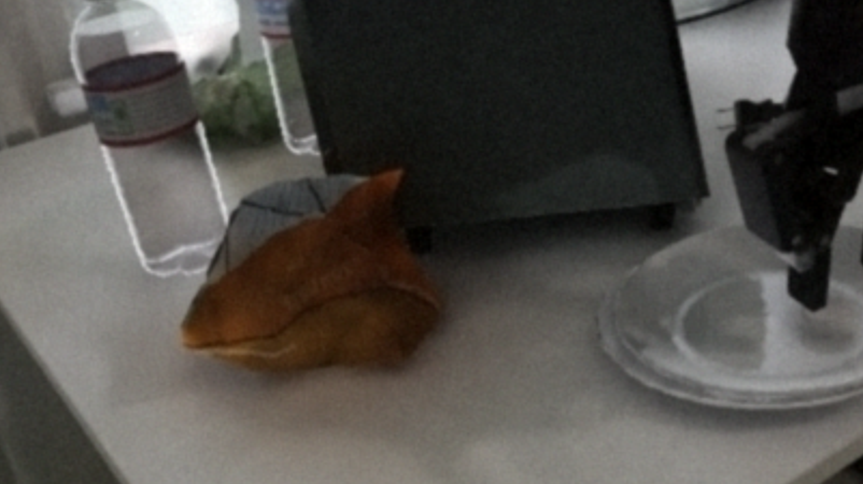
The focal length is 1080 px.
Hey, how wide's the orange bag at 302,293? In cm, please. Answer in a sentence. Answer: I'd say 12.4 centimeters.
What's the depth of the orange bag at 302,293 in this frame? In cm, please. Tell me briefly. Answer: 59.4 centimeters.
